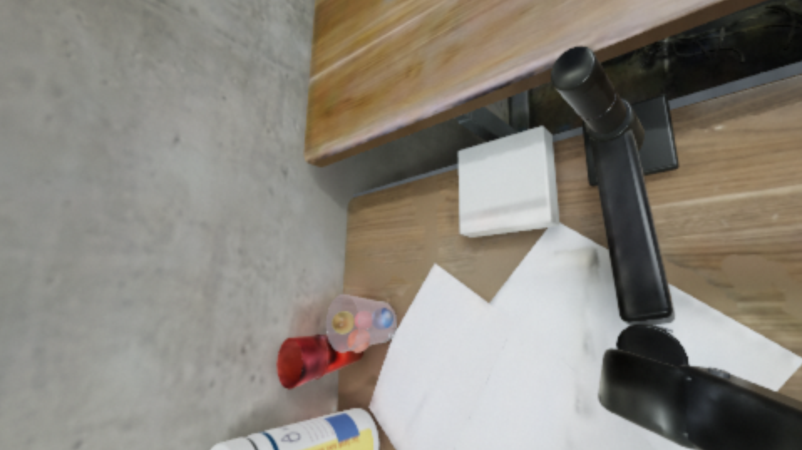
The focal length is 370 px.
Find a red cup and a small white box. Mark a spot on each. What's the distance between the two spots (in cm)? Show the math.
Red cup: at (317, 357), depth ≈ 57.9 cm
Small white box: at (511, 169), depth ≈ 51.4 cm
Offset across the image ≈ 40.7 cm
Depth offset = 57.9 - 51.4 = 6.5 cm
Total distance = sqrt(offset across the image^2 + depth offset^2) = sqrt(40.7^2 + 6.5^2) = 41.2 cm
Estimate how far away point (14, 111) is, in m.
0.415
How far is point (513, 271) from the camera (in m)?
0.525
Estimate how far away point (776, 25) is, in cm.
100.2
